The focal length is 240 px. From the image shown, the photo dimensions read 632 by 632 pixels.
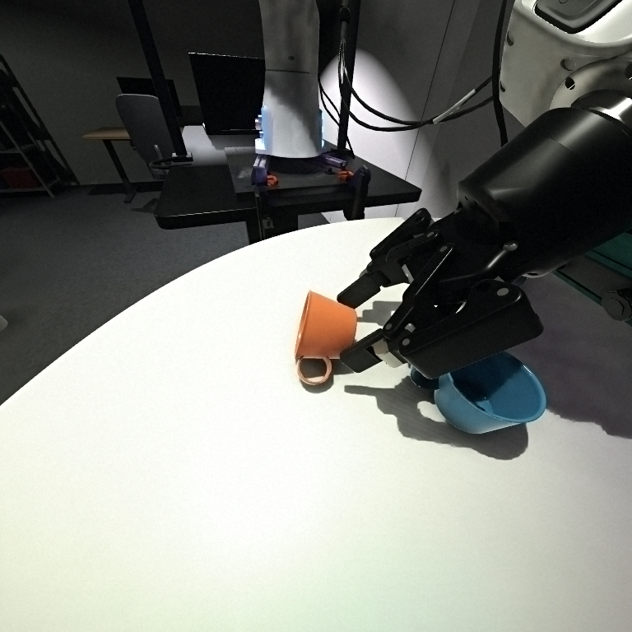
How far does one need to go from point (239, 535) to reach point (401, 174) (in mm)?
1916

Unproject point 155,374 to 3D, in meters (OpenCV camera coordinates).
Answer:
(-0.131, 0.048, 0.191)

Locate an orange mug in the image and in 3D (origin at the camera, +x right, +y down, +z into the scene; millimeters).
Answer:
(322, 332), at (5, 12, 173)

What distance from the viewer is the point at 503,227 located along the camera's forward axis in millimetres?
124

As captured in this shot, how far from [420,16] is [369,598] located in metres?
2.099

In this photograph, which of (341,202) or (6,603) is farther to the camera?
(341,202)

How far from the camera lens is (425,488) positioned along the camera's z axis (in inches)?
5.65

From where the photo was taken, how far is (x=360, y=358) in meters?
0.163

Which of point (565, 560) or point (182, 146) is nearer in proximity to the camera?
point (565, 560)

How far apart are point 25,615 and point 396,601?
6.59 inches

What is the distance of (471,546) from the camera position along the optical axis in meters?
0.126

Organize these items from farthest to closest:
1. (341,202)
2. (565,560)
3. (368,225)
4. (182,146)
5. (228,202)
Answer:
(182,146)
(341,202)
(228,202)
(368,225)
(565,560)

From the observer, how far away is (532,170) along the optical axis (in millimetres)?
110

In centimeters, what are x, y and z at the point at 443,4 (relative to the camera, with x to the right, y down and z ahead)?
(59.9, -145.8, 110.2)

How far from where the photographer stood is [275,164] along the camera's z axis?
0.641m

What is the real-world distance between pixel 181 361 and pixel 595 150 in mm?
275

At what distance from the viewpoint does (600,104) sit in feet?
0.337

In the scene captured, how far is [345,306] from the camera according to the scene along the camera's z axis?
0.192 meters
